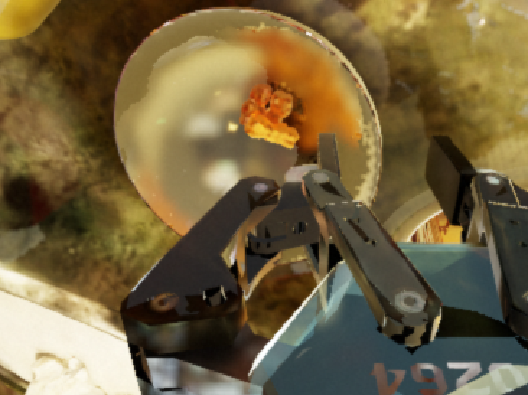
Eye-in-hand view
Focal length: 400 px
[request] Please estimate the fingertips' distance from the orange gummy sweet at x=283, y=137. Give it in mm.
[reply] About 61 mm
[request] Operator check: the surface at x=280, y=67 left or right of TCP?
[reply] Left
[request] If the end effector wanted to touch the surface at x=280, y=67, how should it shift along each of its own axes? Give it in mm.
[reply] Left 45 mm, up 26 mm, forward 52 mm
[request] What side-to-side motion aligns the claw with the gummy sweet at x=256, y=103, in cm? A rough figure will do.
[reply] Left 6 cm
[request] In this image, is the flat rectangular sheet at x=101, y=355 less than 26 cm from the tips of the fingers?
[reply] No
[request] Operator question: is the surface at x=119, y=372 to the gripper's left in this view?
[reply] Yes
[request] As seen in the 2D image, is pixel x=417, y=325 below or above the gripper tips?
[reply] Below
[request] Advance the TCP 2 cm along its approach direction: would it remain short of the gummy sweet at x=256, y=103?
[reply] Yes
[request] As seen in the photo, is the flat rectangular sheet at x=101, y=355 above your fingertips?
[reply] No
